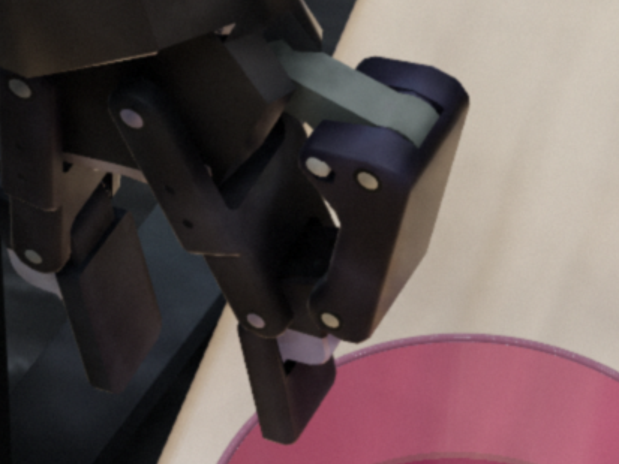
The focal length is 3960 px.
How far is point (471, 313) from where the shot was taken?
94.2 centimetres

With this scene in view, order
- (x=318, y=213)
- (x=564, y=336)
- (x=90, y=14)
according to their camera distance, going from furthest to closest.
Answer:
(x=564, y=336) → (x=318, y=213) → (x=90, y=14)

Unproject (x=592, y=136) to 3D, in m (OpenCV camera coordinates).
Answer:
(0.070, -0.024, 0.978)

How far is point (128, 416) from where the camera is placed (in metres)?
2.087

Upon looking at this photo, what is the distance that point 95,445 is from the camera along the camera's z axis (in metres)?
2.074

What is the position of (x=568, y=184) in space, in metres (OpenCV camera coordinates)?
(0.063, -0.012, 0.968)

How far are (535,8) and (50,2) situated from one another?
0.317 m

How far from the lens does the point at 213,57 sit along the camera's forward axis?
2.399 feet

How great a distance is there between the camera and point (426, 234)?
771mm

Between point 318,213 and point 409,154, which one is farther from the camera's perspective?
point 318,213

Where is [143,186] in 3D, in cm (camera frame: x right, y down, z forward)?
(-9.5, -2.6, 226.1)

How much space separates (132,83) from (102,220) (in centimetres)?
7.5

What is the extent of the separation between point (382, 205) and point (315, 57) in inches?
1.21

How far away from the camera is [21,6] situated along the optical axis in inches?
27.79

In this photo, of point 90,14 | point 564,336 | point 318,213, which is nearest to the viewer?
point 90,14

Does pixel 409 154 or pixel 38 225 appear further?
pixel 38 225

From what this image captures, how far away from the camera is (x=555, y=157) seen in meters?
0.974

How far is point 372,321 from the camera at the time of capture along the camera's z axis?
0.764 metres

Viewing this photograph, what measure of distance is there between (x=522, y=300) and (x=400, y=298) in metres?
0.029

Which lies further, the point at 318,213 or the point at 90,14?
the point at 318,213

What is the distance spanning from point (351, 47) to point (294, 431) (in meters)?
0.203

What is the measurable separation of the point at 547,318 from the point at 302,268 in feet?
0.580

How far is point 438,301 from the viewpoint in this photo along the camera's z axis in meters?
0.944
